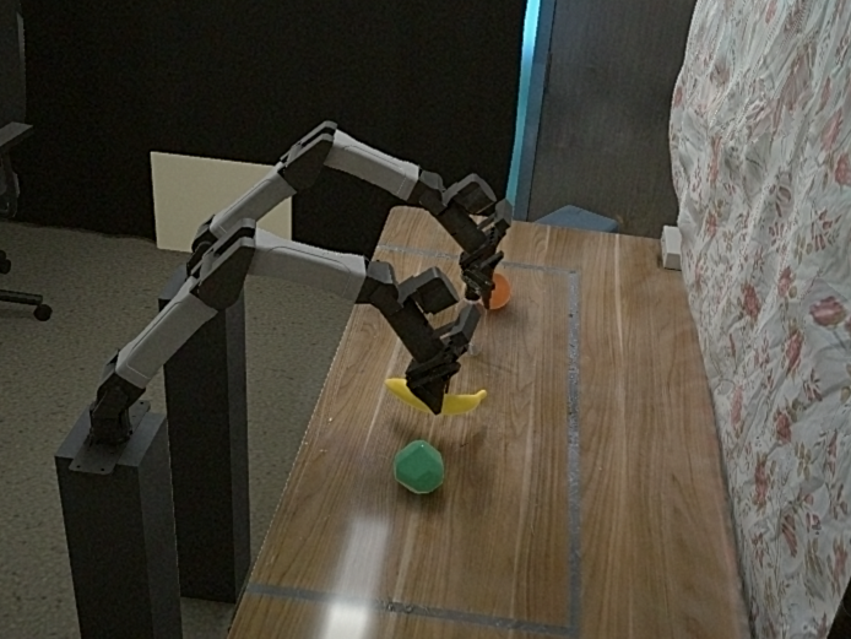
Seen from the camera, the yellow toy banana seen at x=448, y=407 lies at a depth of 1.8 m.
